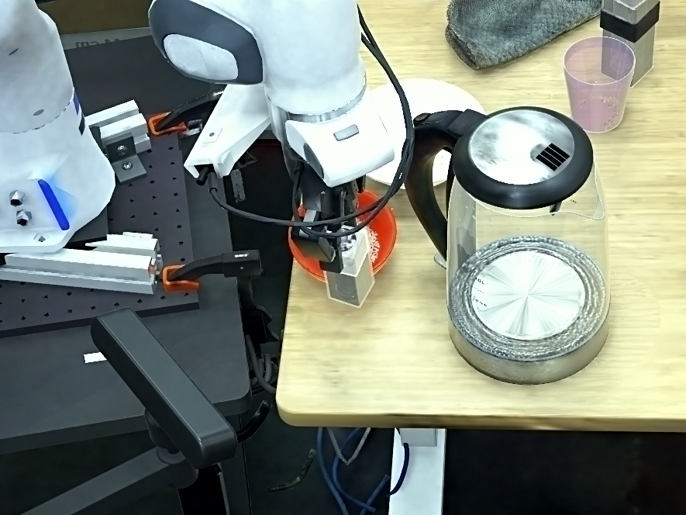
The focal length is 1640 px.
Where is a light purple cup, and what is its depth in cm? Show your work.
Position in the image: (608, 60)
Edge pixels: (599, 36), (599, 132)
Size in the image = 132 - 36 = 96 px
Real size ~ 10.2 cm
Distance from the camera = focal length * real size / size in the image = 1640 * 10.2 / 96 = 174.2 cm
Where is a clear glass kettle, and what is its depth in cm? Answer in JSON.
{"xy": [513, 302], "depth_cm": 149.2}
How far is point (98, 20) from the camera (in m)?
2.923
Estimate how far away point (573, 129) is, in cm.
145.2
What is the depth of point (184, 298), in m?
1.764
